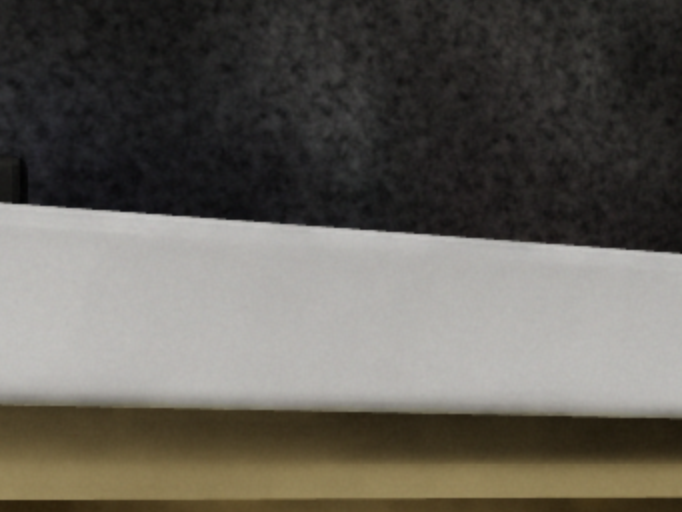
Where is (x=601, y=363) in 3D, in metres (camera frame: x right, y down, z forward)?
(0.029, 0.012, 0.085)

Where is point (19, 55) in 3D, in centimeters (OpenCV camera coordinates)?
(-32.2, -19.9, 88.7)

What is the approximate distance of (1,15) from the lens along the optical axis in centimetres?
88.8

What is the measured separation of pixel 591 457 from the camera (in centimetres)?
10.3

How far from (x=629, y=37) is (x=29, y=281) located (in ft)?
3.315

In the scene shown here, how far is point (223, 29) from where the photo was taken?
3.000ft

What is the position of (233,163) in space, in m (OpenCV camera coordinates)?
(-0.114, -0.098, 0.905)

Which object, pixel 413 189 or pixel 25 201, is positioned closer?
pixel 25 201

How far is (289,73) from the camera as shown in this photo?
3.018ft

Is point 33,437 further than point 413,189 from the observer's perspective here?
No

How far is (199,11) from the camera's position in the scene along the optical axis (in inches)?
35.93

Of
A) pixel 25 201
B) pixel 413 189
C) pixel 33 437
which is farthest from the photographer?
pixel 413 189

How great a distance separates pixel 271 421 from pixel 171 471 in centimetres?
1.3

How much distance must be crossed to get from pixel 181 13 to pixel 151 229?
34.61 inches

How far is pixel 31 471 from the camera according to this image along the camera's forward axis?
9.5 cm

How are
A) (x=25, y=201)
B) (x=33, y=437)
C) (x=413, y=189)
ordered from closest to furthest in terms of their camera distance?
(x=33, y=437) < (x=25, y=201) < (x=413, y=189)

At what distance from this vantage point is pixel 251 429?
98mm

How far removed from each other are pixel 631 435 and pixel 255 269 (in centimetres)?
5.8

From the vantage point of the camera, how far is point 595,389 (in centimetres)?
8.5

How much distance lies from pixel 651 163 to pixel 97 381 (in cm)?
98.6

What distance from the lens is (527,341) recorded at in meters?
0.084

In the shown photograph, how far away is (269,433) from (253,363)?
0.82 inches
